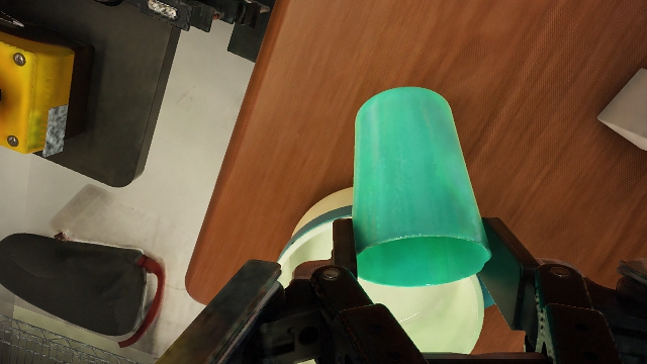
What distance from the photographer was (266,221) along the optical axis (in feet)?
1.049

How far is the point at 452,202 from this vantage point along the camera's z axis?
0.147 metres

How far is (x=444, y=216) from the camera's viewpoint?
14.2cm

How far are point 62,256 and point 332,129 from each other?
1.180 m

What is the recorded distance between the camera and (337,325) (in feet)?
0.327

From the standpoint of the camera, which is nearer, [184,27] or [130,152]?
[184,27]

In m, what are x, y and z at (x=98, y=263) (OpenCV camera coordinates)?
(-0.596, 0.215, 1.211)

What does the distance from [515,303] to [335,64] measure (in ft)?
0.606

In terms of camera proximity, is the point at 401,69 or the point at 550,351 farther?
the point at 401,69

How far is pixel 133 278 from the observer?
1.228 metres

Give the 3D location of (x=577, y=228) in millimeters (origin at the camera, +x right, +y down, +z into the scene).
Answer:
(165, 30, 296)

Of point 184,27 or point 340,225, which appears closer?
point 340,225

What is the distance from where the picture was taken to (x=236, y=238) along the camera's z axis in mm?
327

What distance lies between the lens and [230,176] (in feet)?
1.017

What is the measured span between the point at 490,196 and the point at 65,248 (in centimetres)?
124.6

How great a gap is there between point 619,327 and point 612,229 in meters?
0.212

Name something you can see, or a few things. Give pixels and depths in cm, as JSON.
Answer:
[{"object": "teal cup", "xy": [438, 220], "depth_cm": 14.1}]

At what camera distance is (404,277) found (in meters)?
0.180
